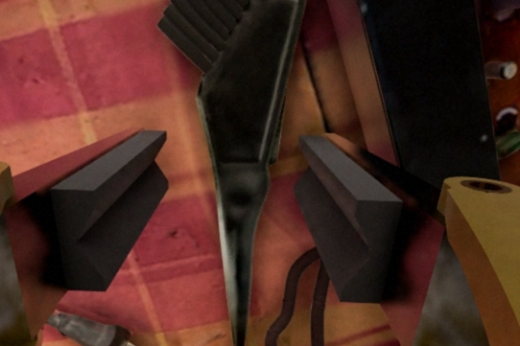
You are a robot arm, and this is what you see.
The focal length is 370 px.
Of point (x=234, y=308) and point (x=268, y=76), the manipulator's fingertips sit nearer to point (x=268, y=76).
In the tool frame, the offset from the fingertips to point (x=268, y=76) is 0.5 inches to the right, 1.1 inches up and 0.2 inches forward.
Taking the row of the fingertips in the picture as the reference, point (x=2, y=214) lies below it.
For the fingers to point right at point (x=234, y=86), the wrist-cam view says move up.
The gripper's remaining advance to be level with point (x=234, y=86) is 0.2 inches.
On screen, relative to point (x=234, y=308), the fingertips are higher.
